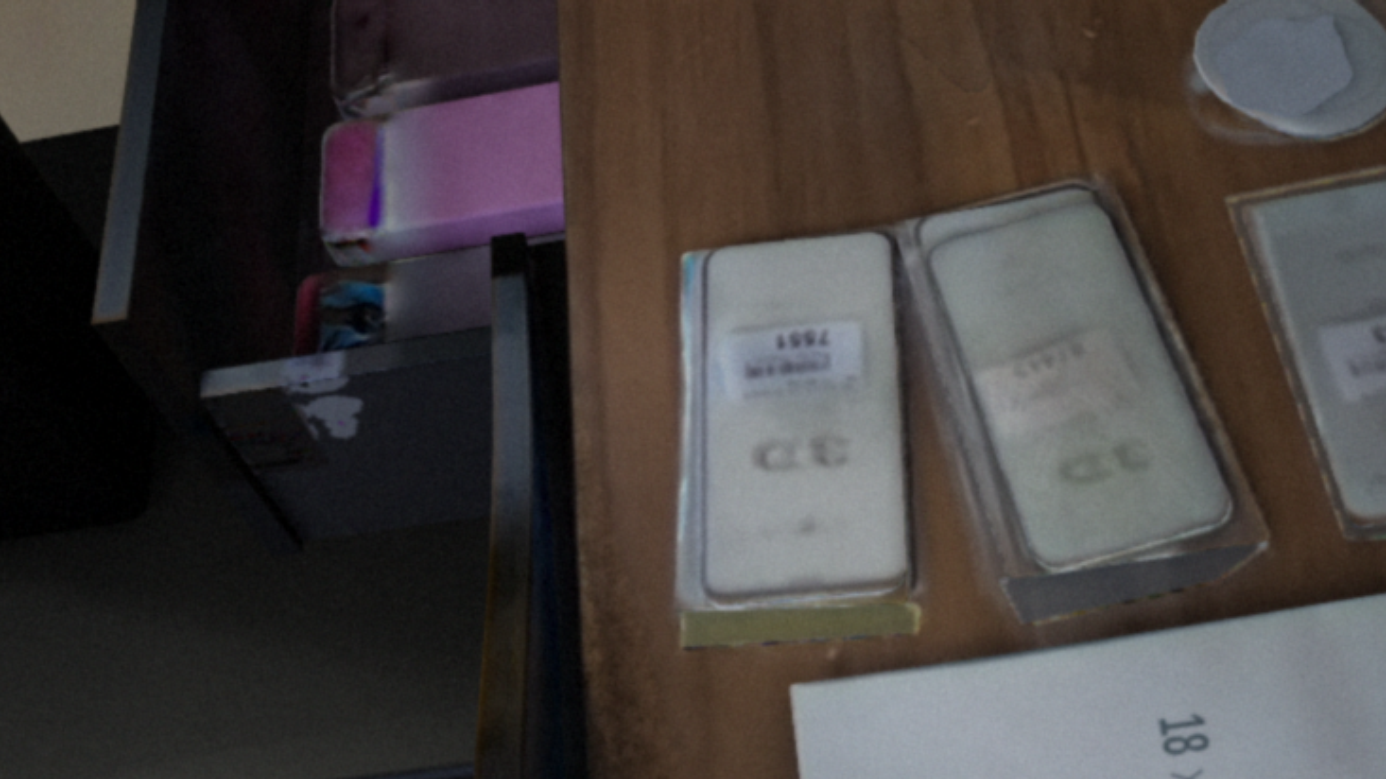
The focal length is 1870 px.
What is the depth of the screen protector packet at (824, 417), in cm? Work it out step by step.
Actual span ≈ 6.8 cm
Endpoints: (703, 423), (899, 414)
Apparent span = √((899 - 703)² + (423 - 414)²) = 196 px
Distance from the camera = focal length × actual span / apparent span = 1870 × 6.8 / 196 = 64.9 cm
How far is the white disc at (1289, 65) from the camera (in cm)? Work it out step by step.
Actual span ≈ 4.4 cm
Endpoints: (1225, 87), (1344, 47)
Apparent span = √((1344 - 1225)² + (87 - 47)²) = 126 px
Distance from the camera = focal length × actual span / apparent span = 1870 × 4.4 / 126 = 65.3 cm
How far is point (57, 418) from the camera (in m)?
1.114
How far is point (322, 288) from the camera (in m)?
0.893
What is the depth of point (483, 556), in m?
1.144
